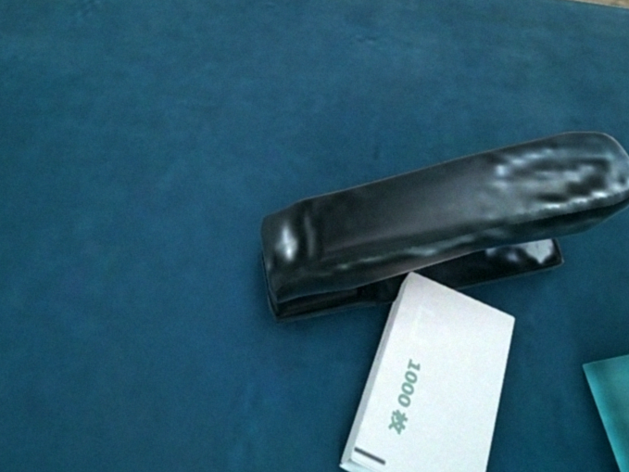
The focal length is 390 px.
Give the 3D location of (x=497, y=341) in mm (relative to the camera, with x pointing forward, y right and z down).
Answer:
(129, 60, 34)

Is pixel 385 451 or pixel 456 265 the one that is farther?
pixel 456 265

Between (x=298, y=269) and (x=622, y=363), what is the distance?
109 millimetres

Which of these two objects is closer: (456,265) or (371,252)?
(371,252)

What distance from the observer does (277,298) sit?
0.386 feet

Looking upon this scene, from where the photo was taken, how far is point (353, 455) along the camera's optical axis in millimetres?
109

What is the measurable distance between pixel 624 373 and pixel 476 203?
7.7cm

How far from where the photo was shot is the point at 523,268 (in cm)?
15.1

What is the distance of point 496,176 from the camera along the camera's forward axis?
0.370 ft

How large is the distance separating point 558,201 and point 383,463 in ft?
0.284

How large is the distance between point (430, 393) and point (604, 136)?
9.2 cm

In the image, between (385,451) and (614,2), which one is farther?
(614,2)

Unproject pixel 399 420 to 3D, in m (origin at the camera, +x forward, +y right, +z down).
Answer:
(0.115, 0.025, 0.053)

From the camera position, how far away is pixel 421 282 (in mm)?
136

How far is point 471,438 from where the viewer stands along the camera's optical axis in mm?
114

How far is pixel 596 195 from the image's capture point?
0.109 metres

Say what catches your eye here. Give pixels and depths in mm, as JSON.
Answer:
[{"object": "black stapler", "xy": [392, 230], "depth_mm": 109}, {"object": "small white box", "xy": [408, 395], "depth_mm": 118}]

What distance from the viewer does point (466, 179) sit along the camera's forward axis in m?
0.113
